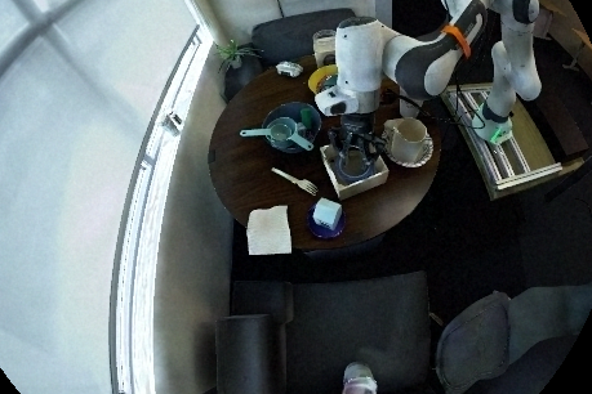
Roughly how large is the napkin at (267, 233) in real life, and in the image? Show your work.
Actual size ≈ 11.5 cm
Edges: (265, 210), (270, 253)
Size in pixels = √((270 - 265)² + (253 - 210)²) = 43 px
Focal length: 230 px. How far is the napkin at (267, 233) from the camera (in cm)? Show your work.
Distance from the camera = focal length · actual size / size in pixels = 230 · 11.5 / 43 = 61.5 cm
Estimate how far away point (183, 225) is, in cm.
109.4
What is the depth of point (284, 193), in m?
0.630
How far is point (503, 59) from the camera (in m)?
0.448
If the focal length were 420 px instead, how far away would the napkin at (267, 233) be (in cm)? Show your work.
Distance from the camera = focal length · actual size / size in pixels = 420 · 11.5 / 43 = 112.3 cm
